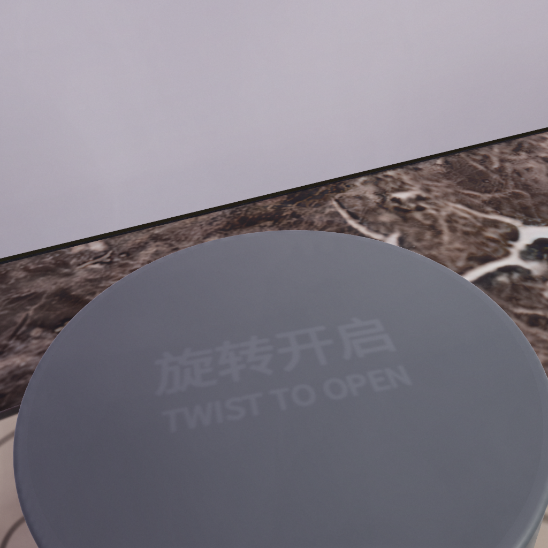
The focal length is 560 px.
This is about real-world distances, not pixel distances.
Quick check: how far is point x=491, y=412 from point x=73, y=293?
23 cm or so.

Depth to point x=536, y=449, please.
The depth is 5 cm.

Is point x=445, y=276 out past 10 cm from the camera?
nope

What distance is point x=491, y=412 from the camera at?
Around 5 cm.

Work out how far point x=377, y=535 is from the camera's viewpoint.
Depth: 4 cm.

